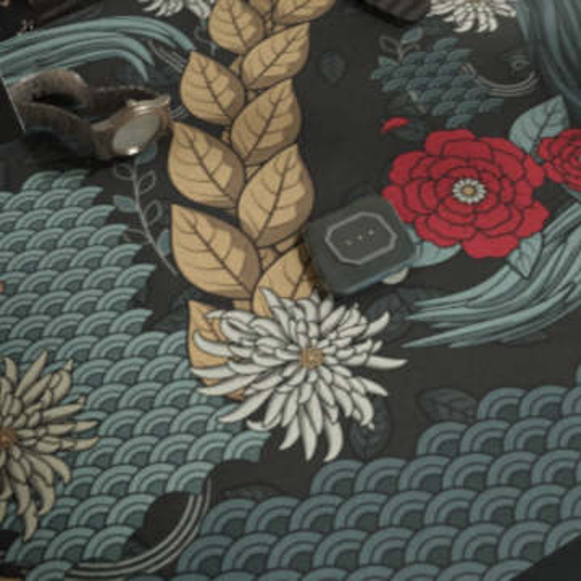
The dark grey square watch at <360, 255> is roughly 4.1 cm across.
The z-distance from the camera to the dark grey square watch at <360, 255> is 37.8 cm.
